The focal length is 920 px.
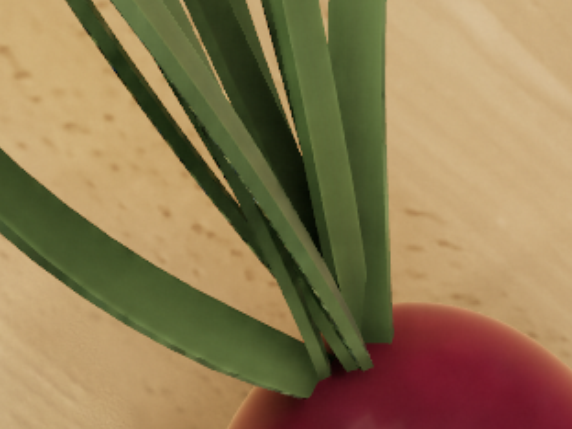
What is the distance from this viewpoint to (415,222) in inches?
8.42

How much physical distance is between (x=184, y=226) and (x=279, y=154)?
0.411ft

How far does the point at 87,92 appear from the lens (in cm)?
21.0

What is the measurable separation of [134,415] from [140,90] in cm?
14.9

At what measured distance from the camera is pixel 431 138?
0.211m

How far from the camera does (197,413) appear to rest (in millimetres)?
219

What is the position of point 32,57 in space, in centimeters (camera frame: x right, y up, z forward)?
(-5.5, 3.4, 20.9)

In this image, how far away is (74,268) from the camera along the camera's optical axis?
0.259 ft

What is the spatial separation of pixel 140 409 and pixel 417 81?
0.100 m

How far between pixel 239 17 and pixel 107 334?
0.430 feet

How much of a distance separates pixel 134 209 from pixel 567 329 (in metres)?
0.106

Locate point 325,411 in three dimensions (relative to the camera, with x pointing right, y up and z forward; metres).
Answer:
(0.004, -0.020, 0.091)

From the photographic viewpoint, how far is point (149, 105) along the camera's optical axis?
8.5 centimetres

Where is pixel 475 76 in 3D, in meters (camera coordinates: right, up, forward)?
(0.043, 0.032, 0.210)

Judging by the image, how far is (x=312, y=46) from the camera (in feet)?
0.268

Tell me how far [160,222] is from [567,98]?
3.85 inches

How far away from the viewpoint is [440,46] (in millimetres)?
209

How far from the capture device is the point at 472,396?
0.089 meters
